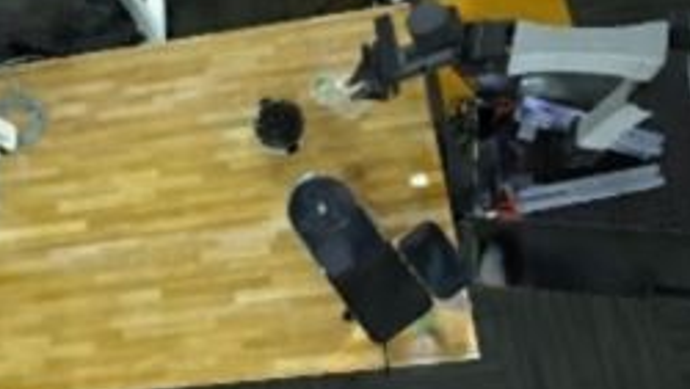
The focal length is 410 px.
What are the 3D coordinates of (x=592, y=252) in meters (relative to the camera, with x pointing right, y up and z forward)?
(0.530, -0.130, 1.034)

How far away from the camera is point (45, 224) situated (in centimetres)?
97.0

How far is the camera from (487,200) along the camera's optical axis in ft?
3.42

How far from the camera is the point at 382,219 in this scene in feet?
3.37

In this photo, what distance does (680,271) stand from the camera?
103.7 cm

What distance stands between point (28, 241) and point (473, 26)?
3.703 feet

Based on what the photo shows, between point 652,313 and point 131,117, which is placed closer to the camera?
point 131,117

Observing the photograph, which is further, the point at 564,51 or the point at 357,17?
the point at 357,17

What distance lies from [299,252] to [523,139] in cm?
59.9

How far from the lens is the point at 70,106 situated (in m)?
1.04

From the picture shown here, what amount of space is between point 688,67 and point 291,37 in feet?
2.71

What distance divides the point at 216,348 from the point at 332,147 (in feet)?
1.85

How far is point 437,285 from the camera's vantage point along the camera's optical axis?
69.7 cm

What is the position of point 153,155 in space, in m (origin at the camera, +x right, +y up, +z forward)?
(-0.524, 0.102, 1.025)

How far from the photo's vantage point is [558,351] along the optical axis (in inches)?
67.59

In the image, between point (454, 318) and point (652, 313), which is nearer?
point (454, 318)

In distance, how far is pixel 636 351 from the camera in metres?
1.74

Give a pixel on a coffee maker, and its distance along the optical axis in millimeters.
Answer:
[335,235], 704 millimeters
